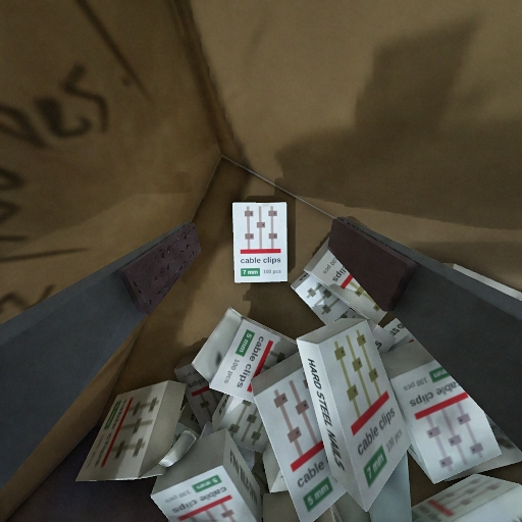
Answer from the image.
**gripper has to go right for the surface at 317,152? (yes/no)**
yes

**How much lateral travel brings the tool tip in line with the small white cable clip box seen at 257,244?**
left: 0.7 centimetres

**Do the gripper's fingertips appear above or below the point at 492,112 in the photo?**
below

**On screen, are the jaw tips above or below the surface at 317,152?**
below

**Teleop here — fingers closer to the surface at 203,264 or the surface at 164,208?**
the surface at 164,208

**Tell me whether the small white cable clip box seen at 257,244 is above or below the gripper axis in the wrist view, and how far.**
down: 3.7 centimetres

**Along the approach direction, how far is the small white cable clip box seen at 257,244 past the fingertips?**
7.3 centimetres

